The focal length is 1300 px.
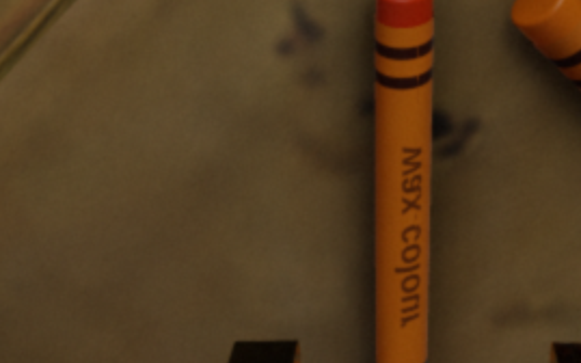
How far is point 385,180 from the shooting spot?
0.618ft

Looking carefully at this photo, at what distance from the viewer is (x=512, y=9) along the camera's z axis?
179 mm

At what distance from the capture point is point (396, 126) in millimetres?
183

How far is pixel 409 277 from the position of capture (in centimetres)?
19.7

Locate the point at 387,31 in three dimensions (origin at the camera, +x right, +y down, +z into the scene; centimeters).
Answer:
(1.3, -2.0, 17.6)

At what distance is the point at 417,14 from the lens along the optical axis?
17.5 centimetres

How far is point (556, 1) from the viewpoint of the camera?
0.567ft

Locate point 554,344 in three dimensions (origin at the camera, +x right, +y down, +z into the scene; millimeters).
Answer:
(28, 17, 139)

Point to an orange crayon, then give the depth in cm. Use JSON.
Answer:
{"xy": [402, 212], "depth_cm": 19.1}

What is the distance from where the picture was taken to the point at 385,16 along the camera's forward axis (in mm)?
175

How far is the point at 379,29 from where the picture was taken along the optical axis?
0.177 meters

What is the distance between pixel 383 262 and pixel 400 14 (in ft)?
0.135
